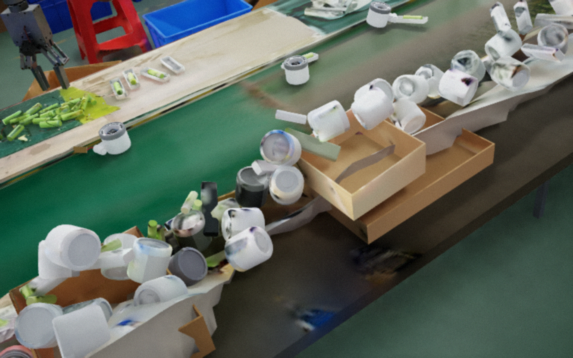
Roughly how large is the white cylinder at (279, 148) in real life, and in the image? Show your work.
Actual size ≈ 7.3 cm
Opposite edges: (261, 141), (300, 156)
Apparent size = √((300 − 261)² + (156 − 141)²) = 42 px
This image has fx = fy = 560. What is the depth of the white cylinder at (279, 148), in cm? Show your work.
Depth = focal length × actual size / apparent size = 560 × 7.3 / 42 = 97.3 cm
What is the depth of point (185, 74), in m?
1.49
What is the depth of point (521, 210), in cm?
192.0
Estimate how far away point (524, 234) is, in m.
1.84
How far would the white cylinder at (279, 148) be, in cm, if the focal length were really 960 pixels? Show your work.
Depth = focal length × actual size / apparent size = 960 × 7.3 / 42 = 166.9 cm
